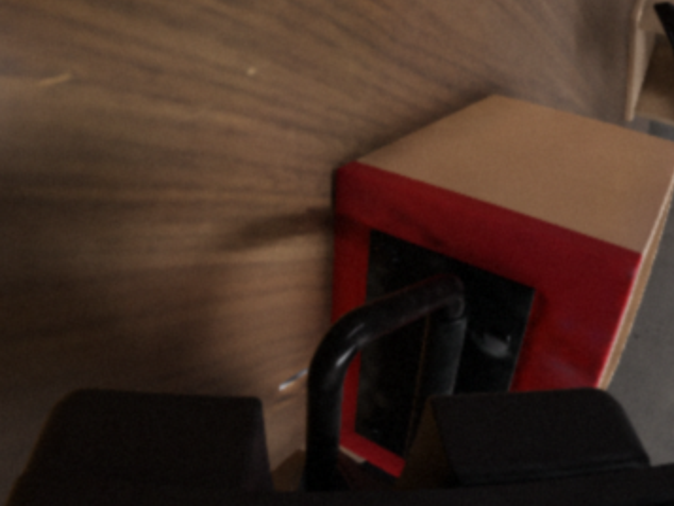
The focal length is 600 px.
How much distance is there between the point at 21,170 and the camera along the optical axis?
95 millimetres

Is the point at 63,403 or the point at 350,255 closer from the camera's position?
the point at 63,403

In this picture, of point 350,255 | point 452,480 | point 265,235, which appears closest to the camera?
point 452,480

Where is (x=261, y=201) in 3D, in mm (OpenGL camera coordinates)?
(-20, 13, -153)

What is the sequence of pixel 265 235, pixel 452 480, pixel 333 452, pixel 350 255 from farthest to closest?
pixel 350 255 → pixel 265 235 → pixel 333 452 → pixel 452 480

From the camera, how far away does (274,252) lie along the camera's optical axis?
16.5cm

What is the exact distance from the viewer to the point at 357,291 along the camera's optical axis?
188 millimetres

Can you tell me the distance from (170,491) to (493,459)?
26mm

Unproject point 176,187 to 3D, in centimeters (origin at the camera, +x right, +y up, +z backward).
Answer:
(-3.5, 1.4, -12.8)

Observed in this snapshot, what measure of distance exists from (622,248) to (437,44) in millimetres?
105

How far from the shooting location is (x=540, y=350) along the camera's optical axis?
6.08 inches

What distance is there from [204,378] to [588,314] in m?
0.102

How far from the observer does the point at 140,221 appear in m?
0.122

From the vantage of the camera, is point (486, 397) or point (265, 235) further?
point (265, 235)

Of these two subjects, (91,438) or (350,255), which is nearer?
(91,438)

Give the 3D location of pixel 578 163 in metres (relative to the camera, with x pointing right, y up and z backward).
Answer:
(0.081, 0.029, -0.187)

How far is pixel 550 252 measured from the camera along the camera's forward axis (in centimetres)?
14.2

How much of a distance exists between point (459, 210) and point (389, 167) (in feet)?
0.104

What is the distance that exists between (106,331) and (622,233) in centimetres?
12.9

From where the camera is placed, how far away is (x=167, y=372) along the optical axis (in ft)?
0.474

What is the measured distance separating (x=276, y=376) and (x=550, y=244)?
0.095 meters

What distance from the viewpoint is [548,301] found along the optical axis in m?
0.147

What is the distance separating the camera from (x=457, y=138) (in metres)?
0.201
